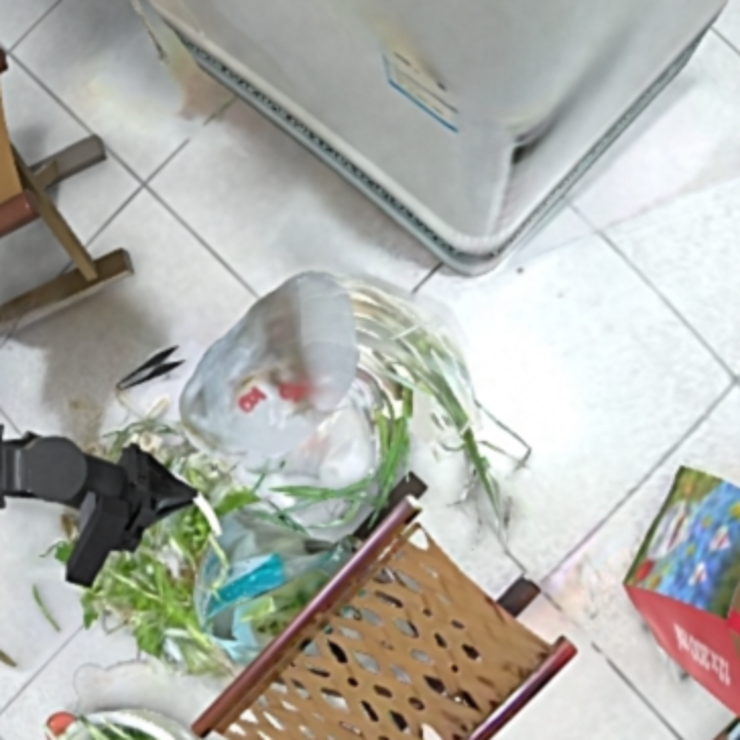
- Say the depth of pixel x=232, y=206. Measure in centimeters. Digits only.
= 104.5
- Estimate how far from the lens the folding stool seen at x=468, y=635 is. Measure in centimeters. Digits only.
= 66.6
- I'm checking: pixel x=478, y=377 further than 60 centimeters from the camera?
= yep
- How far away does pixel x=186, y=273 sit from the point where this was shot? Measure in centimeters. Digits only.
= 104.2
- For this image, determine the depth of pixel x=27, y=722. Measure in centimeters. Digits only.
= 100.1
